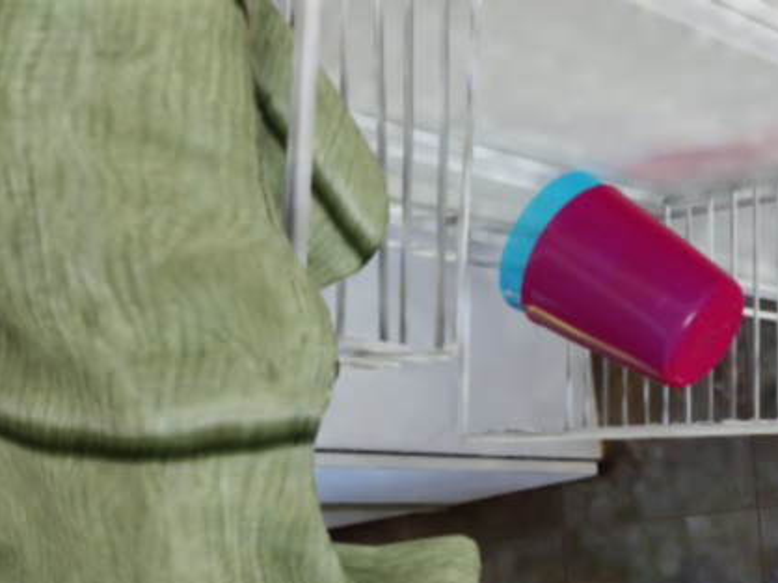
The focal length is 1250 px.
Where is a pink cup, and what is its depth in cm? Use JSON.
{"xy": [641, 317], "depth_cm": 56.0}
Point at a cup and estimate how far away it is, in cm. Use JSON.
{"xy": [564, 192], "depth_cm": 59.3}
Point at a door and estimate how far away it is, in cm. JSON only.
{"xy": [706, 120], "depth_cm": 50.5}
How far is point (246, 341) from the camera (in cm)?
21.4
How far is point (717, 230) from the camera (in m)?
0.70
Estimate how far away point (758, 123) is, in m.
0.51
